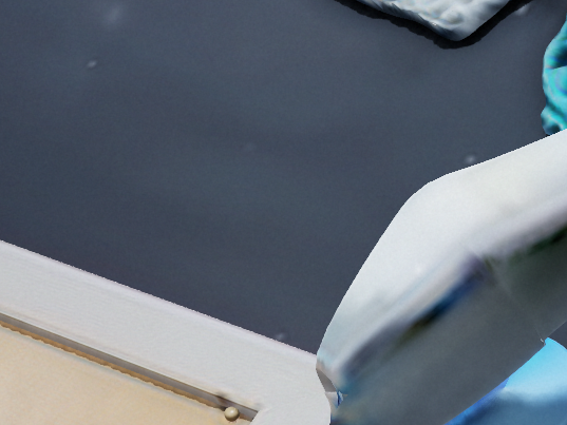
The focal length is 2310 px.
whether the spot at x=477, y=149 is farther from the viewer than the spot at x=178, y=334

Yes.

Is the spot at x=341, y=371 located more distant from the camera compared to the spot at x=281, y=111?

No.

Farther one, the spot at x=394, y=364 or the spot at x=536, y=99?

The spot at x=536, y=99.

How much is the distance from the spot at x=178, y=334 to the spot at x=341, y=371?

19.2 cm.

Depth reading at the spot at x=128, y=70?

71.1 cm.

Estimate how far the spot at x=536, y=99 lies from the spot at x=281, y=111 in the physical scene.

7.6 cm.

